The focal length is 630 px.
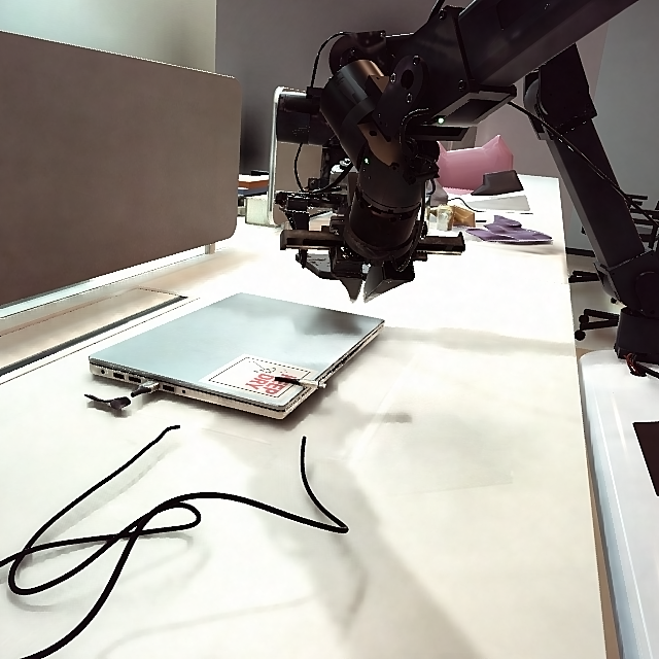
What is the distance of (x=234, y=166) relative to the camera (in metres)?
1.304

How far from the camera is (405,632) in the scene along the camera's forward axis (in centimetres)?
35.5

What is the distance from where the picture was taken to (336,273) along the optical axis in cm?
57.2

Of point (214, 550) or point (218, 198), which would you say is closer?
point (214, 550)

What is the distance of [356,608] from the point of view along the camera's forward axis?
0.371m

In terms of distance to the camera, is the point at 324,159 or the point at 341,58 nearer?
the point at 341,58

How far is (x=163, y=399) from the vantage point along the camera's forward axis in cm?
62.0

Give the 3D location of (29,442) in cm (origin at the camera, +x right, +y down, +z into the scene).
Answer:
(-24.8, 9.3, 52.2)

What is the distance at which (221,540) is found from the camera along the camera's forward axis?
0.420 meters

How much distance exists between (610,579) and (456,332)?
0.480m

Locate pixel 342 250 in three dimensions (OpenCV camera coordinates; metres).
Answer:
(0.011, -0.070, 0.563)

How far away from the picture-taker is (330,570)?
0.400m

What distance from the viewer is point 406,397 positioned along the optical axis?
66.7 cm

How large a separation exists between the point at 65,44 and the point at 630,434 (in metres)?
0.819

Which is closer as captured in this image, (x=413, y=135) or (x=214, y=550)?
(x=214, y=550)

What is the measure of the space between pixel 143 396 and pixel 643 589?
0.453m

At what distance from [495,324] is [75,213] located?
632mm
